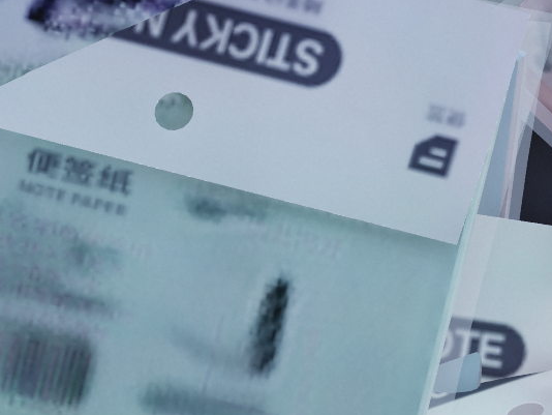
> Determine the distance from point (454,127) to the green note pack at (290,302).
3.4 centimetres
> Say the depth of point (454,127).
57.3 centimetres
> distance camera the green note pack at (290,302)
58.0 centimetres
> What's the range from the camera to point (398,186)?
57.2 centimetres
> What distance separates point (239,390) from the camera?
58.0 centimetres
> What distance is point (81,333) from the camera at?
58.4 centimetres
> 100 centimetres: is point (98,45) farther than that from the camera?
no
